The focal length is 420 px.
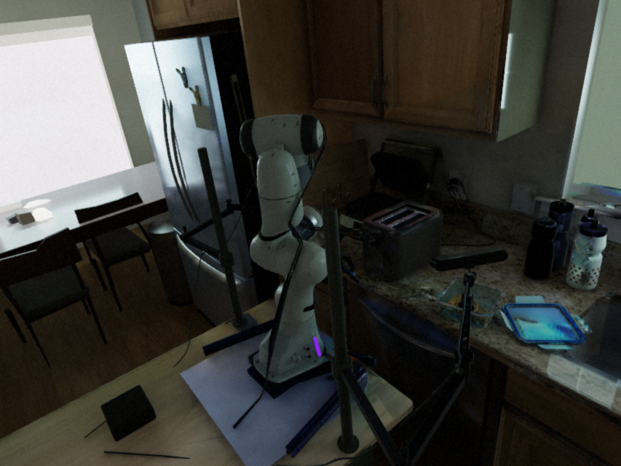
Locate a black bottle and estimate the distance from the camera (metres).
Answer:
[535, 262], 1.462 metres

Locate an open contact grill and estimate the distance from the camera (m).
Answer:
[391, 176], 1.999 m

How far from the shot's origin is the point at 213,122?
5.659 feet

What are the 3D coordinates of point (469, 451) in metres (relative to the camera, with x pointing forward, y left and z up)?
(1.496, -0.550, -0.755)

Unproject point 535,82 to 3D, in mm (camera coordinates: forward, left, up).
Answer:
(1397, -720, 482)

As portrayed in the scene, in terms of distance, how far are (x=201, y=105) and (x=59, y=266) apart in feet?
4.850

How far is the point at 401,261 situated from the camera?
4.970ft

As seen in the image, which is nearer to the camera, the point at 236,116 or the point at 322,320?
the point at 236,116

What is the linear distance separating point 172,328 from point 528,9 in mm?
2613

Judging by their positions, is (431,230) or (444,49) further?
(431,230)

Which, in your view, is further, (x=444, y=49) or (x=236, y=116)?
(x=236, y=116)

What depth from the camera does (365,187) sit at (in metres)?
2.203

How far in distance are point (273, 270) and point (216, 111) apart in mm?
857

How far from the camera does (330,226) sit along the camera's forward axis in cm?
77.8

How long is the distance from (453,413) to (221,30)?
2385mm

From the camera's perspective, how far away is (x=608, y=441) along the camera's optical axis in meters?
1.070

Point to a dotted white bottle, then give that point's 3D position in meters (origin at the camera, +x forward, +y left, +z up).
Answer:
(587, 278), at (1.396, -0.879, -0.145)

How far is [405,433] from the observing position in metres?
1.750

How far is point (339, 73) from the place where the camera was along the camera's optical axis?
1.757m

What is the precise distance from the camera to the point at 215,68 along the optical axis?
65.13 inches

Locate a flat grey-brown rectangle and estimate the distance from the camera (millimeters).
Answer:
(199, 114), 1772 millimeters
